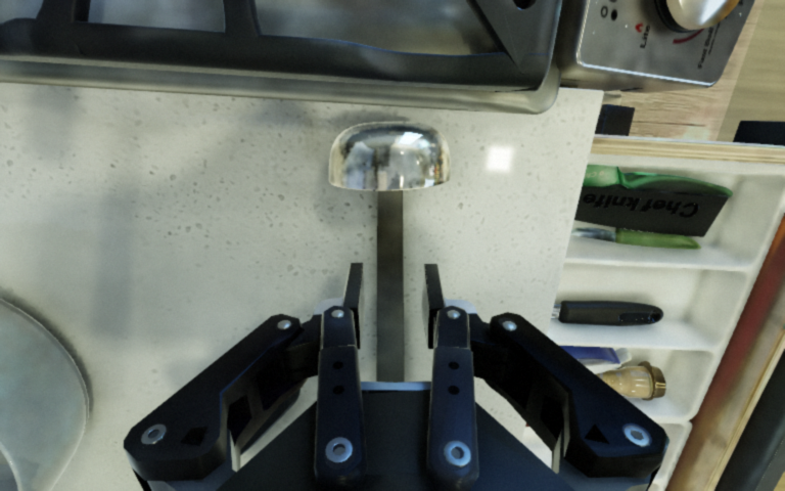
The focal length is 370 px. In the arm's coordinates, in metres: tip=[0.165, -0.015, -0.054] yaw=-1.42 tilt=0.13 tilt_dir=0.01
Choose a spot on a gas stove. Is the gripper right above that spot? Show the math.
Gas stove: pixel (50, 29)
Going straight down, the gripper lands at: (393, 252)
Offset right in the picture ≈ -0.131 m
Offset up in the picture ≈ 0.107 m
Picture right, in the arm's axes = (cos(yaw), sin(yaw)) = (cos(-1.42), sin(-1.42)) = (0.150, -0.989)
Picture up, in the arm's axes = (-sin(yaw), cos(yaw)) = (0.989, 0.150)
Move = offset right × picture right + offset up × picture up = -0.131 × (0.150, -0.989) + 0.107 × (0.989, 0.150) = (0.086, 0.146) m
New position = tip + move = (0.165, -0.015) + (0.086, 0.146) = (0.251, 0.131) m
Distance to move = √(0.086² + 0.146²) = 0.169 m
Lined up (within 0.02 m)? 0.169 ≥ 0.02, so no
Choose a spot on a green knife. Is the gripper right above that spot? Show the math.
Green knife: pixel (590, 178)
Going straight down, the gripper lands at: (393, 252)
Offset right in the picture ≈ 0.194 m
Offset up in the picture ≈ 0.019 m
Picture right, in the arm's axes = (cos(yaw), sin(yaw)) = (cos(-1.42), sin(-1.42)) = (0.150, -0.989)
Picture up, in the arm's axes = (-sin(yaw), cos(yaw)) = (0.989, 0.150)
Move = offset right × picture right + offset up × picture up = 0.194 × (0.150, -0.989) + 0.019 × (0.989, 0.150) = (0.048, -0.189) m
New position = tip + move = (0.165, -0.015) + (0.048, -0.189) = (0.213, -0.204) m
Distance to move = √(0.048² + (-0.189)²) = 0.195 m
Lined up (within 0.02 m)? 0.195 ≥ 0.02, so no
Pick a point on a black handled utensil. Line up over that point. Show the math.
Black handled utensil: pixel (583, 310)
Going straight down, the gripper lands at: (393, 252)
Offset right in the picture ≈ 0.206 m
Offset up in the picture ≈ -0.119 m
Picture right, in the arm's axes = (cos(yaw), sin(yaw)) = (cos(-1.42), sin(-1.42)) = (0.150, -0.989)
Picture up, in the arm's axes = (-sin(yaw), cos(yaw)) = (0.989, 0.150)
Move = offset right × picture right + offset up × picture up = 0.206 × (0.150, -0.989) + (-0.119) × (0.989, 0.150) = (-0.087, -0.222) m
New position = tip + move = (0.165, -0.015) + (-0.087, -0.222) = (0.078, -0.237) m
Distance to move = √((-0.087)² + (-0.222)²) = 0.238 m
Lined up to begin with (within 0.02 m)? 0.238 ≥ 0.02, so no
